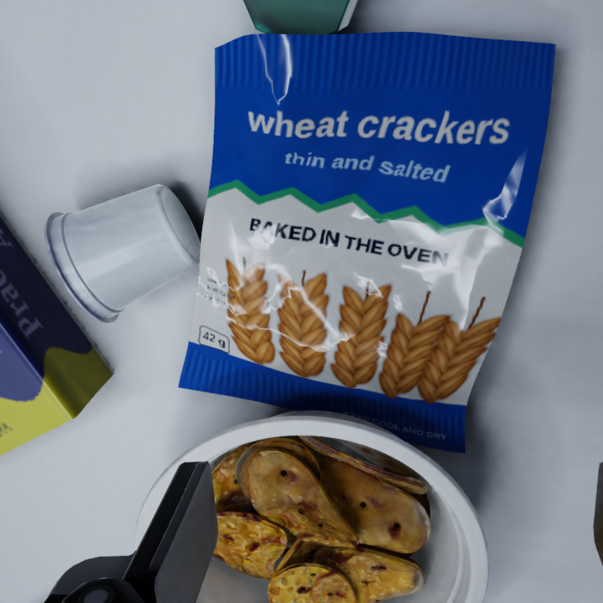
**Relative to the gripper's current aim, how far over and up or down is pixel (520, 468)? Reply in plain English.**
The lateral and vertical move bringing the gripper in line with pixel (520, 468) is 5.5 cm to the right and 11.8 cm down.

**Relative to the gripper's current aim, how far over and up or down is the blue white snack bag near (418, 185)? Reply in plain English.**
The lateral and vertical move bringing the gripper in line with the blue white snack bag near (418, 185) is 0.3 cm to the right and 3.3 cm up.

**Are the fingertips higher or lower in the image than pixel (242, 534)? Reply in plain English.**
In the image, the fingertips appear higher than pixel (242, 534).

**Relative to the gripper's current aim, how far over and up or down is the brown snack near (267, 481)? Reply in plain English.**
The lateral and vertical move bringing the gripper in line with the brown snack near (267, 481) is 6.4 cm to the left and 10.0 cm down.

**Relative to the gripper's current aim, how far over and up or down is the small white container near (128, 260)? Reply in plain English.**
The lateral and vertical move bringing the gripper in line with the small white container near (128, 260) is 11.1 cm to the left and 0.6 cm up.

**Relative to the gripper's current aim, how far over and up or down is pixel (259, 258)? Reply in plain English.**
The lateral and vertical move bringing the gripper in line with pixel (259, 258) is 6.1 cm to the left and 0.4 cm up.

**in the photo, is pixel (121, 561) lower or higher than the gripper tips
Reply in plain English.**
Pixel (121, 561) is lower in the photo.

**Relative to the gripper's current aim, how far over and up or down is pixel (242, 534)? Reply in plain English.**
The lateral and vertical move bringing the gripper in line with pixel (242, 534) is 7.9 cm to the left and 13.1 cm down.

